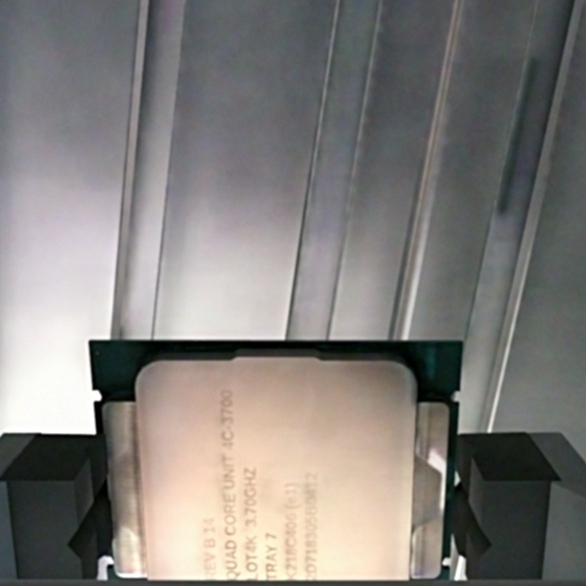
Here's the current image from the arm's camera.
What's the range from the camera to the spot at pixel column 17, row 64? Reply in plain English. From where the picture was taken, the spot at pixel column 17, row 64 is about 6.1 inches away.
Which is further into the scene, the spot at pixel column 539, row 116 or the spot at pixel column 140, row 568? Reply in plain English. Of the two, the spot at pixel column 539, row 116 and the spot at pixel column 140, row 568, the farther is the spot at pixel column 539, row 116.
Tell me the distance from the viewpoint to the spot at pixel column 49, row 368. Reply in plain English. In camera coordinates, the spot at pixel column 49, row 368 has a depth of 6.7 inches.
Distance between the spot at pixel column 49, row 368 and the spot at pixel column 17, row 64 please
Reply in plain English. Going straight from the spot at pixel column 49, row 368 to the spot at pixel column 17, row 64 covers 2.7 inches.
how far behind the spot at pixel column 136, row 572, depth-wise, is the spot at pixel column 189, row 280? Reply in plain English. The distance from the camera to the spot at pixel column 189, row 280 exceeds that to the spot at pixel column 136, row 572 by 2.2 inches.
Work out how far the spot at pixel column 185, row 44 is from the camera's viewpoint. Reply in plain English. The spot at pixel column 185, row 44 appears at a camera distance of 6.0 inches.
Measure how far the spot at pixel column 185, row 44 and the spot at pixel column 189, row 280 are from each other. Reply in plain English. The distance of the spot at pixel column 185, row 44 from the spot at pixel column 189, row 280 is about 2.0 inches.
